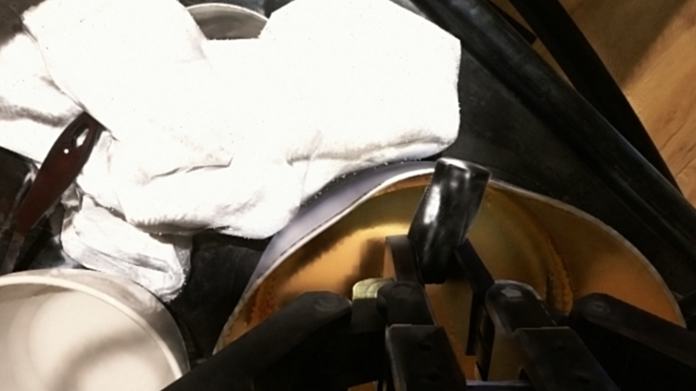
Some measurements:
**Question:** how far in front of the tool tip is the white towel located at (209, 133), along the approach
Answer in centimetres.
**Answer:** 11.3 cm

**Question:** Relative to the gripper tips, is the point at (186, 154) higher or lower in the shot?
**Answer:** higher

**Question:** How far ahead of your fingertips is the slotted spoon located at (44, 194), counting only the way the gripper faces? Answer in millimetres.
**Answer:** 132 mm

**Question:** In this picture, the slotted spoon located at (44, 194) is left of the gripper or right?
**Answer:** left

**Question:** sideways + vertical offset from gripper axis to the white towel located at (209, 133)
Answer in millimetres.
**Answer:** left 93 mm / up 22 mm

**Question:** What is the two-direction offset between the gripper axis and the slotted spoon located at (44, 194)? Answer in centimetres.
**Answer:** left 19.4 cm / down 1.5 cm

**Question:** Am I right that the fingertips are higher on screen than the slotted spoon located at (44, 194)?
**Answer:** no

